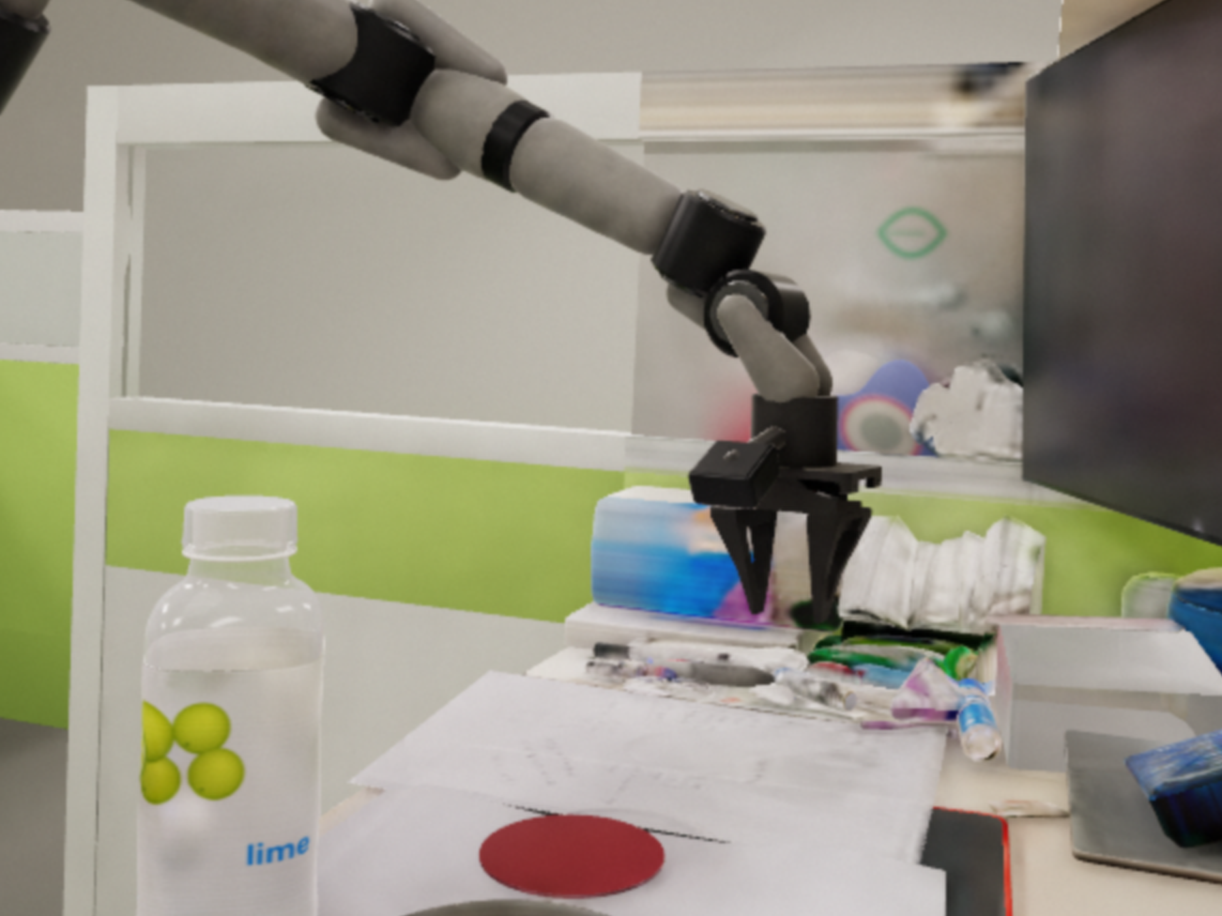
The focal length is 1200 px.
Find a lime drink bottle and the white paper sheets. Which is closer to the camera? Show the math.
Lime drink bottle: at (247, 662), depth ≈ 41.7 cm
White paper sheets: at (544, 737), depth ≈ 73.3 cm
Depths: 41.7 < 73.3
Closer: lime drink bottle
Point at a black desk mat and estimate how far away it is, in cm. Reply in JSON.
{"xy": [983, 835], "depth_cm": 61.3}
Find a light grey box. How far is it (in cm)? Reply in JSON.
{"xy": [1105, 673], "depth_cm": 73.4}
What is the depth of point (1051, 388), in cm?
90.2
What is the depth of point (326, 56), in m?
0.810
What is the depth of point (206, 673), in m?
0.414
